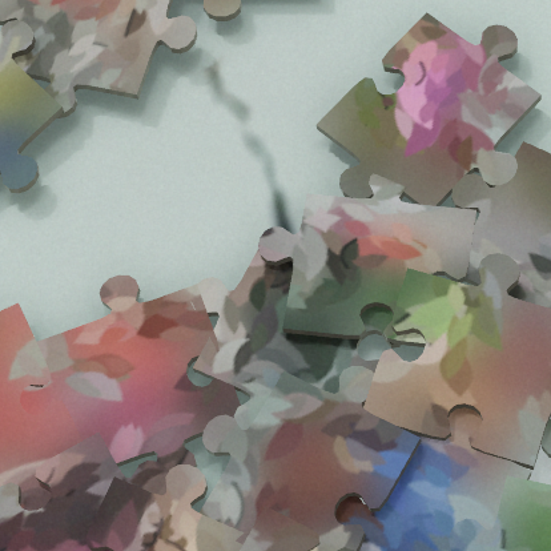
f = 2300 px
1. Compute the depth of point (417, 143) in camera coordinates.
Point (417, 143) sits about 438 mm away.
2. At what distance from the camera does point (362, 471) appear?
409 mm, roughly.
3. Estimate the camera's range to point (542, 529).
About 403 mm.
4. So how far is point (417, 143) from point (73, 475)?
They're about 91 mm apart.
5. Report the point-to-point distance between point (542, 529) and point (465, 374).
Looks like 31 mm.
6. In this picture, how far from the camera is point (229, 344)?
Point (229, 344) sits about 425 mm away.
